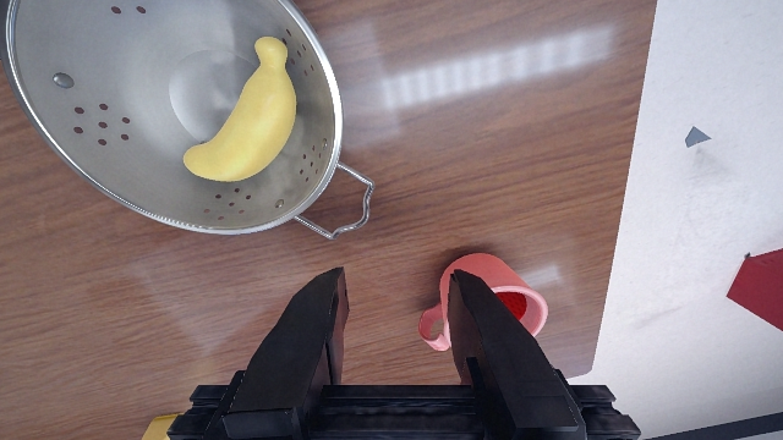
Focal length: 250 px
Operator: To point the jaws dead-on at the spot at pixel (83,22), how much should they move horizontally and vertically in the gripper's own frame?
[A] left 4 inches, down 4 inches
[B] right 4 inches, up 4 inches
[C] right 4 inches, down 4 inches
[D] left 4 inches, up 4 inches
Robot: D
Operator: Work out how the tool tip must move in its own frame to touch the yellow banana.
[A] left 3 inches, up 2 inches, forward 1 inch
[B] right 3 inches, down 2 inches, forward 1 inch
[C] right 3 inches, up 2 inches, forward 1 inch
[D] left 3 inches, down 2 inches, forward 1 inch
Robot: A
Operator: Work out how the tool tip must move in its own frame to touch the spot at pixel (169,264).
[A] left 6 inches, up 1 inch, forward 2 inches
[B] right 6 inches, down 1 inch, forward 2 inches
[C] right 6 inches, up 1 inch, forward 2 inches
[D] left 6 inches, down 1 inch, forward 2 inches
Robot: D
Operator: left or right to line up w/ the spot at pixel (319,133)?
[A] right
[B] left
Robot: B
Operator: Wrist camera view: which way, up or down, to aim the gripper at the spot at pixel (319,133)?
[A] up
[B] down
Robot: A
